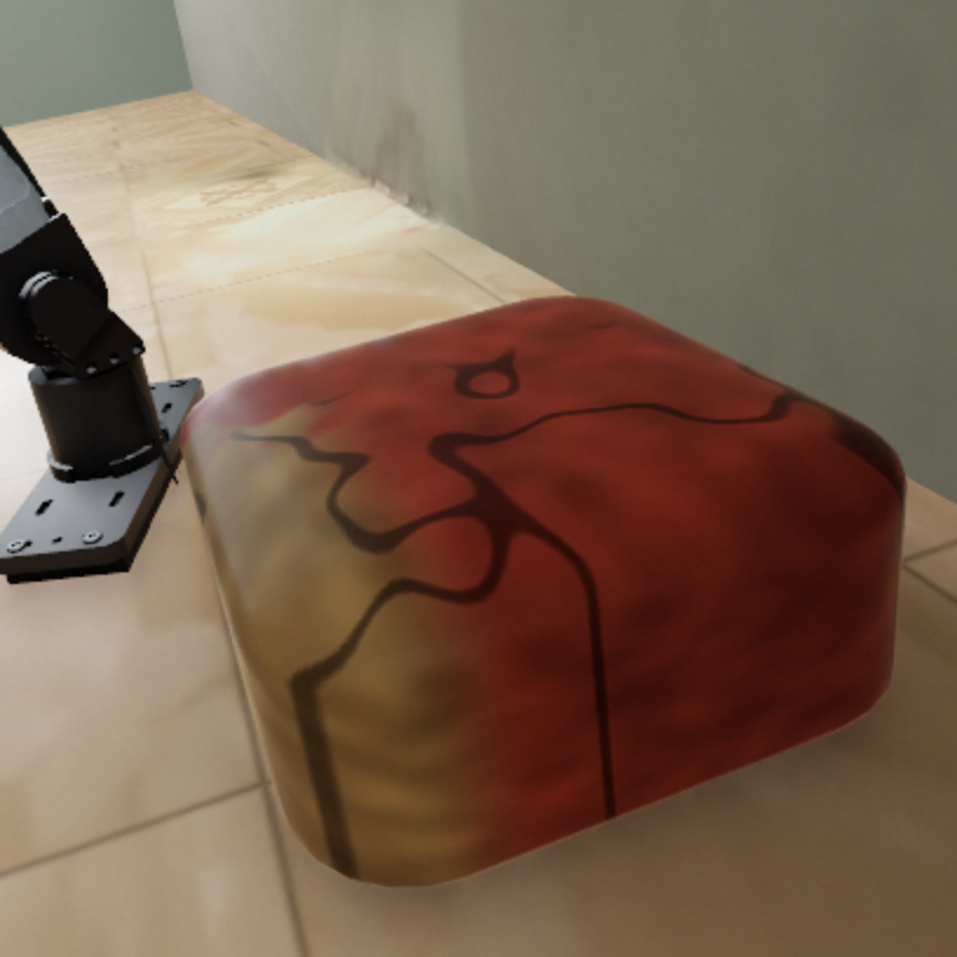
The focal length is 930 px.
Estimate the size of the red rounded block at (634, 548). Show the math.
True size ≈ 19.8 cm
Endpoints: (236, 659), (905, 473)
Size in the image = √((905 - 236)² + (659 - 473)²) = 694 px
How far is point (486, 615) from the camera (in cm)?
24.1
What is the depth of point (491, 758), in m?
0.248
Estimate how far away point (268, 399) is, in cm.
37.5
